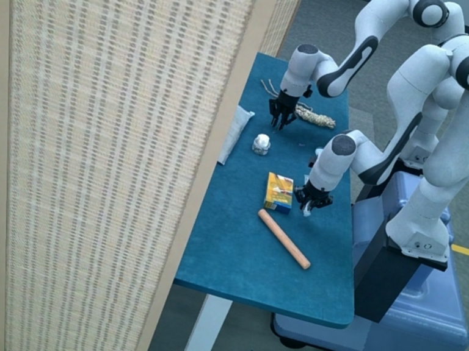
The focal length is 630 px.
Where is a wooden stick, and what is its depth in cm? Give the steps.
Location: (300, 258)
Endpoints: (260, 210), (308, 267)
Apparent span = √((308 − 260)² + (267 − 210)²) = 75 px
Physical span ≈ 24.1 cm
Distance = focal length × physical span ÷ apparent span = 630 × 24.1 ÷ 75 = 202.4 cm
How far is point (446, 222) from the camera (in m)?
2.240
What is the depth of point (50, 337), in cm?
191.1
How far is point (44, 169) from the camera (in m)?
1.494
